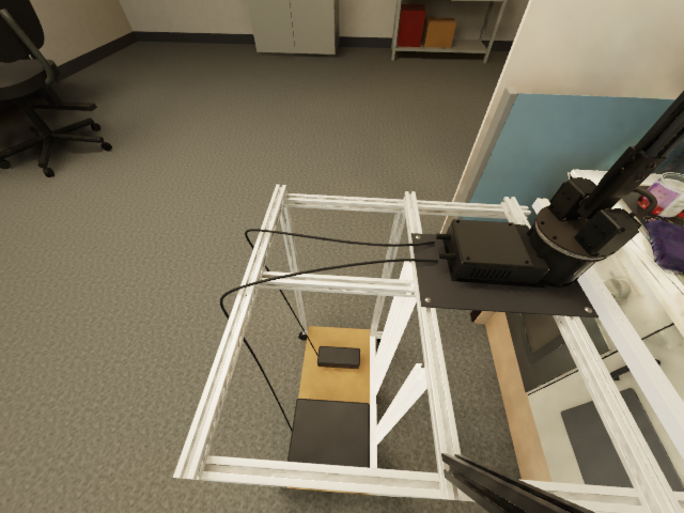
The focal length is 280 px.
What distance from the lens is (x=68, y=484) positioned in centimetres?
81.4

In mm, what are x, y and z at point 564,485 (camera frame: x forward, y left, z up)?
(280, -223, -229)

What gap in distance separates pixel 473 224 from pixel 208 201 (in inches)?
61.10

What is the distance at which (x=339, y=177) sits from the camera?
1.753 metres

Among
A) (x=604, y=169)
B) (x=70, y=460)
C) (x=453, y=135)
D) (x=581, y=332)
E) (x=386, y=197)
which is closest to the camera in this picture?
(x=581, y=332)

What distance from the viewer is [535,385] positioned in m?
0.703

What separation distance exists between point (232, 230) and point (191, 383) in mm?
755

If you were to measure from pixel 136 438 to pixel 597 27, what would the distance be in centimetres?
167.0

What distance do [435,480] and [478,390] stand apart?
2.698 ft

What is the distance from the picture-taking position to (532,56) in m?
0.694

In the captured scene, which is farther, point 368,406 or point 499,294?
point 368,406

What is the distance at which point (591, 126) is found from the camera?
682mm

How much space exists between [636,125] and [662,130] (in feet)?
1.938

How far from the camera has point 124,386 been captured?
983 mm

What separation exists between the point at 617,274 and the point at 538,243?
257 mm

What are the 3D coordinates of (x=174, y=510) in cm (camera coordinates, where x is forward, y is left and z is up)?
(77.9, 46.4, -70.4)

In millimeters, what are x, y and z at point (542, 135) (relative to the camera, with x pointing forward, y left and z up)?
(710, -507, 307)

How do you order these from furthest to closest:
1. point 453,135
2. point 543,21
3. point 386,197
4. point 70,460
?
point 453,135 > point 386,197 > point 70,460 > point 543,21

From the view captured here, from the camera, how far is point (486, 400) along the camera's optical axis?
0.952 m

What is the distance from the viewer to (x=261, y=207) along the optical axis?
157.7cm

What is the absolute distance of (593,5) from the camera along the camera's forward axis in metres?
0.615

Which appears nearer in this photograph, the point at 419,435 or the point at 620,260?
the point at 620,260
